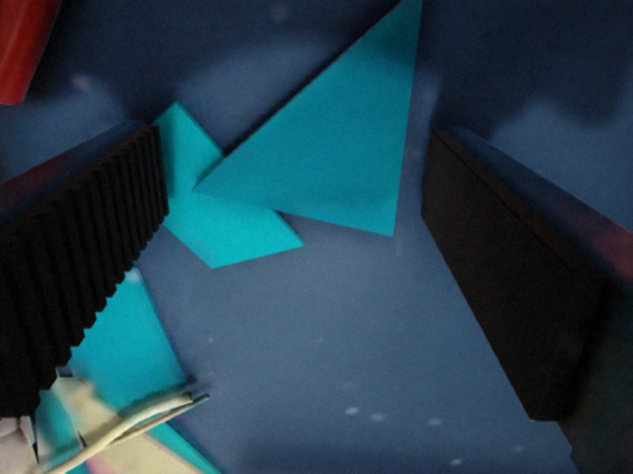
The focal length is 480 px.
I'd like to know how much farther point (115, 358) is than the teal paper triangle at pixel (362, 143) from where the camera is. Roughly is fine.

3 cm

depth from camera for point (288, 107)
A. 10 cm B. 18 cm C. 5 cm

A

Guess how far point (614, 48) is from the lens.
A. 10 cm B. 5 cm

A

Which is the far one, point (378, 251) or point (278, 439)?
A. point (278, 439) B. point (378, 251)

A

